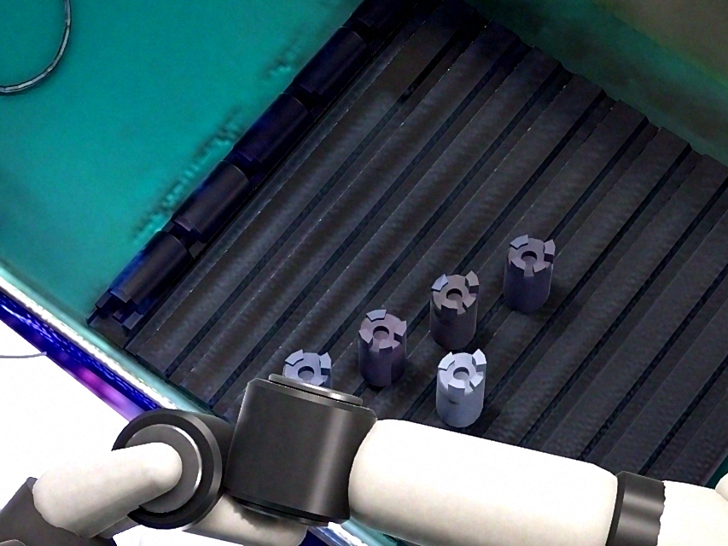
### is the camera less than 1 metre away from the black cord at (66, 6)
No

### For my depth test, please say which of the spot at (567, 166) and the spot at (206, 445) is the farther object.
spot at (567, 166)

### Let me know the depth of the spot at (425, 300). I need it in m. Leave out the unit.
1.65

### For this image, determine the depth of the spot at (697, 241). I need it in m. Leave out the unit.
1.67

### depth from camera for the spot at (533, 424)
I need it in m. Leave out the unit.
1.61

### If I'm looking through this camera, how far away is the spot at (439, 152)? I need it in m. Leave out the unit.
1.70

